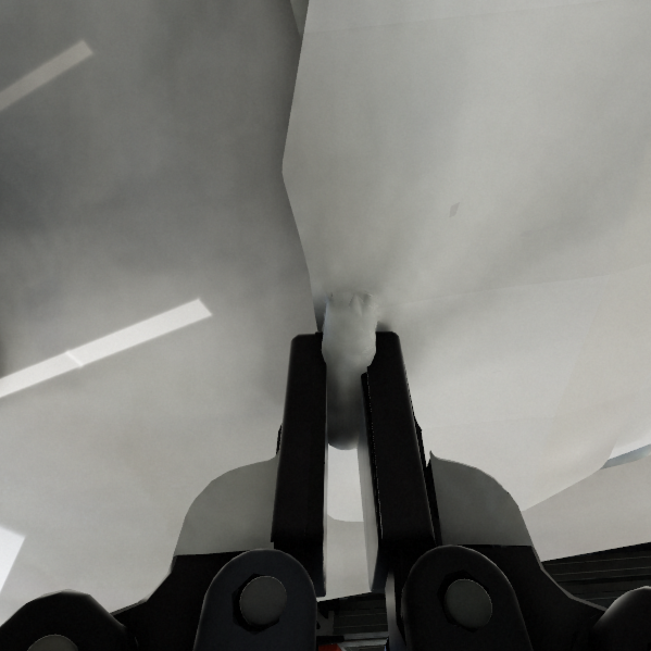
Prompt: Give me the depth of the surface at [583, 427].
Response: 11.1 cm.

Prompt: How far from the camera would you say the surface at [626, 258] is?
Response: 7.8 cm.

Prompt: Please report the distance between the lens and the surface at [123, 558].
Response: 22.5 cm.

